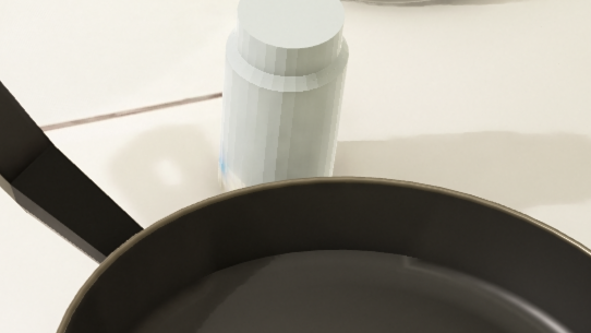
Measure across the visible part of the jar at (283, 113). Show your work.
True size ≈ 4.8 cm
Edges: (221, 109), (339, 118)
Apparent size = √((339 − 221)² + (118 − 109)²) = 118 px
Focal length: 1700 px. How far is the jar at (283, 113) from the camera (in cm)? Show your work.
Distance from the camera = focal length × true size ÷ apparent size = 1700 × 4.8 ÷ 118 = 69.2 cm
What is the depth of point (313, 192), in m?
0.644
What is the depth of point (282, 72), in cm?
66.3
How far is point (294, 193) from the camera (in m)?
0.643
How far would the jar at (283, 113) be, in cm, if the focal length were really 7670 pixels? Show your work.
Distance from the camera = focal length × true size ÷ apparent size = 7670 × 4.8 ÷ 118 = 312.0 cm
